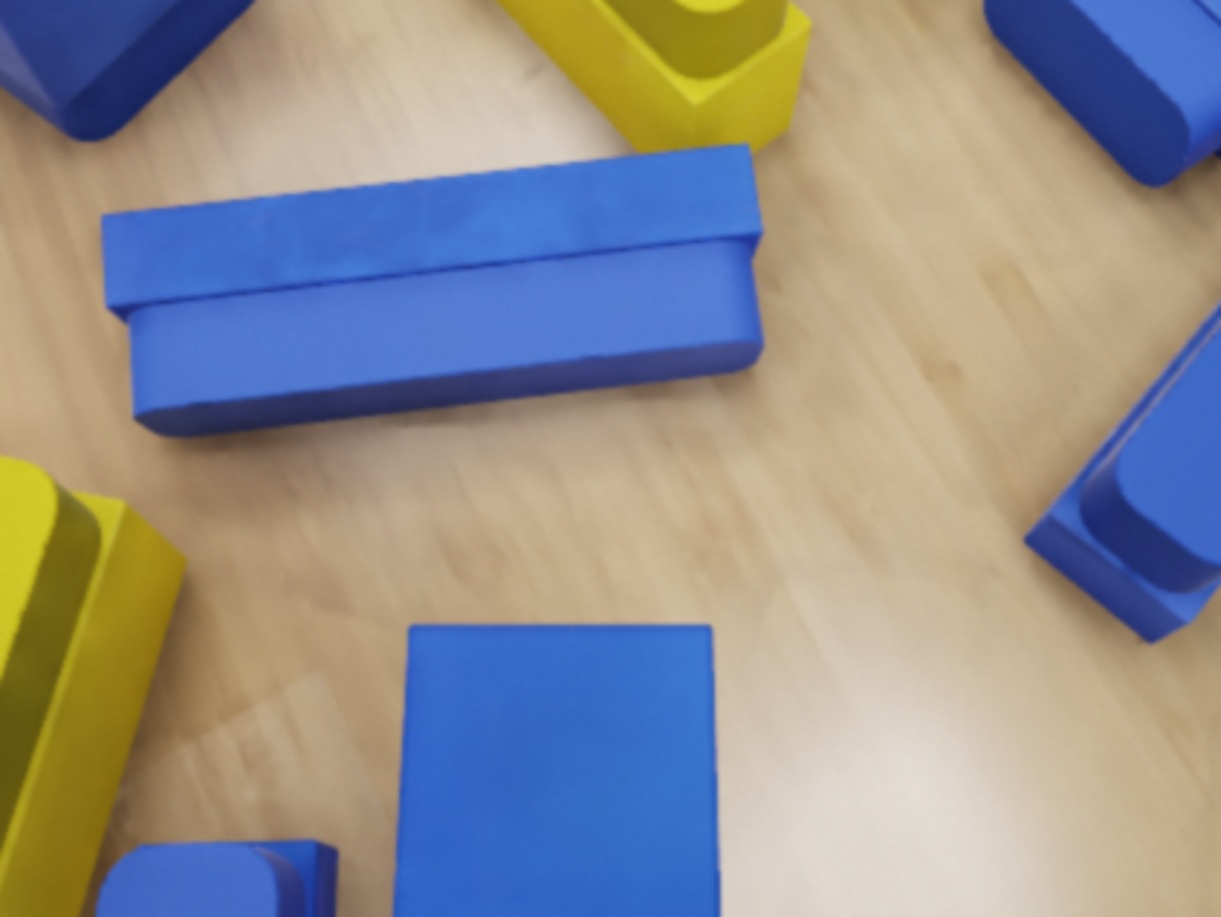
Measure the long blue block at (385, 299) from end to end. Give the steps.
Actual size ≈ 12.0 cm
Edges: (127, 328), (751, 258)
Size in the image = √((751 − 127)² + (328 − 258)²) = 628 px
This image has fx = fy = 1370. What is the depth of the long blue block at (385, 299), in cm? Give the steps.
Depth = focal length × actual size ÷ size in the image = 1370 × 12.0 ÷ 628 = 26.2 cm
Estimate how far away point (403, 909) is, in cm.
13.0
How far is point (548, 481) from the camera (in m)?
0.280
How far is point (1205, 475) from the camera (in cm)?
23.8
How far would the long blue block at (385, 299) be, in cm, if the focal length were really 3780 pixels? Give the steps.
Depth = focal length × actual size ÷ size in the image = 3780 × 12.0 ÷ 628 = 72.2 cm
